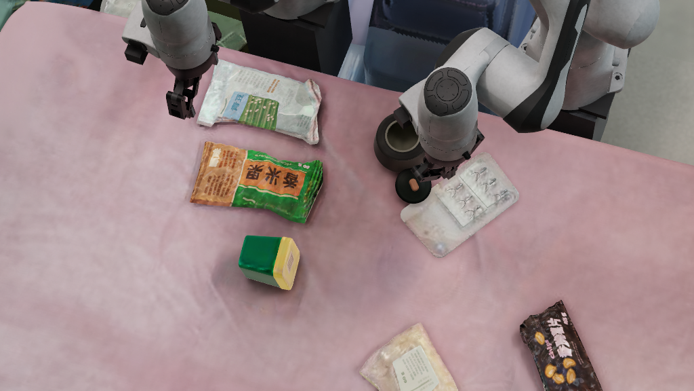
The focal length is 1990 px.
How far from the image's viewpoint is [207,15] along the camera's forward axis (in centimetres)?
282.7

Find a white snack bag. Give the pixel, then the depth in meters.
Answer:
(247,91), 3.325 meters

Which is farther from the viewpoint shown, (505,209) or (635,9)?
(505,209)

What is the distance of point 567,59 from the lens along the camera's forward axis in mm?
2829

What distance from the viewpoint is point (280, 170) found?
3272mm

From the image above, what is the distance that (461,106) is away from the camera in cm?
282.0

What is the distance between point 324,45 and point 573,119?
473mm

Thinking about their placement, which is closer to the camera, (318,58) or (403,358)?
(403,358)

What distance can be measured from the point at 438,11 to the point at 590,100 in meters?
0.320

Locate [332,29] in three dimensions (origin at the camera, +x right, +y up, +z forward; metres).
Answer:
(-0.026, 0.293, 3.533)

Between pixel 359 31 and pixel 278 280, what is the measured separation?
0.748 meters

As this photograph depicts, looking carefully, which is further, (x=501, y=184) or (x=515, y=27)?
(x=515, y=27)

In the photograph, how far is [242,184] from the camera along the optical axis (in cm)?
327.3

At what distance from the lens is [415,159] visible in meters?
3.252

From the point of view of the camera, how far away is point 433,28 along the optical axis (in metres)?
3.507

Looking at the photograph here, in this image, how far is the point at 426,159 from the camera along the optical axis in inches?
119.94

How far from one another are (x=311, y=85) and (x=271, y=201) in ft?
0.711

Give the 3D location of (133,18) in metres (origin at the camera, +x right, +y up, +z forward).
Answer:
(-0.307, 0.254, 2.871)

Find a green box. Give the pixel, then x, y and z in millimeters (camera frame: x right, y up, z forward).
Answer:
[260,261], at (-138, -105, 3175)
